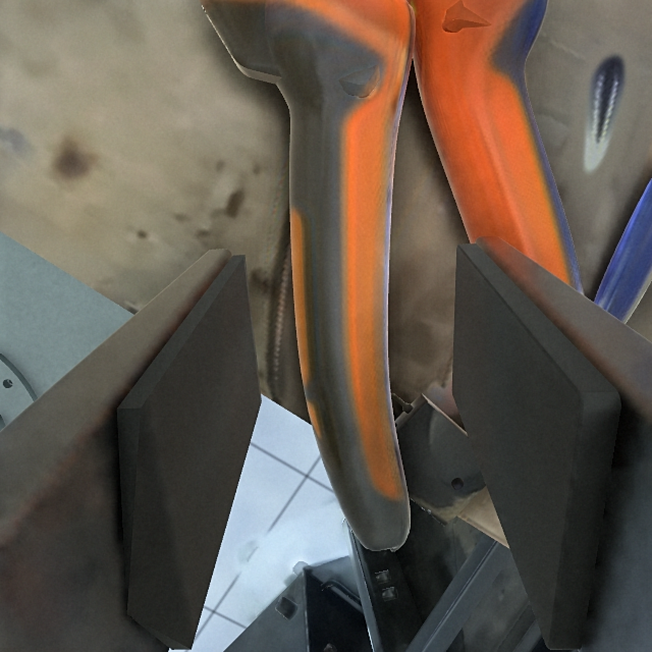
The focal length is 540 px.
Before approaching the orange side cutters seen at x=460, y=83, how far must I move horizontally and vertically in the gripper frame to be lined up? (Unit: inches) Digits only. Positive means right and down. (0.7, -1.6)
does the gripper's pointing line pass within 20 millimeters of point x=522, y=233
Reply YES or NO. NO
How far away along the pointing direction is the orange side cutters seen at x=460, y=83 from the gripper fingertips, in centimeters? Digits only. 1.9
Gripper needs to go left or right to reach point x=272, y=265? left
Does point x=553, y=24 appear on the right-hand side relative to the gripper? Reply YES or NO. YES
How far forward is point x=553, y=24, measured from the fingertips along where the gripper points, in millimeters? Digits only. 43
